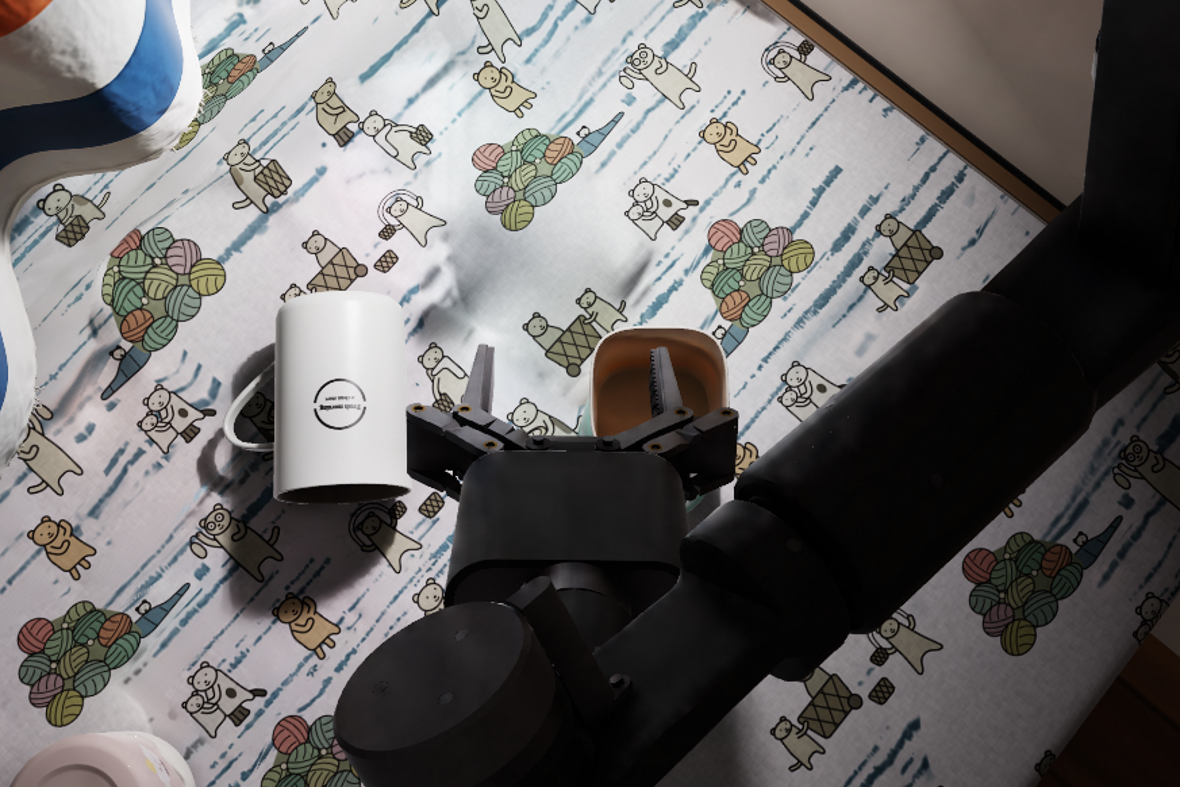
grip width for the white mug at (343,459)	0.108 m
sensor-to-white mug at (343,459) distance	0.916 m
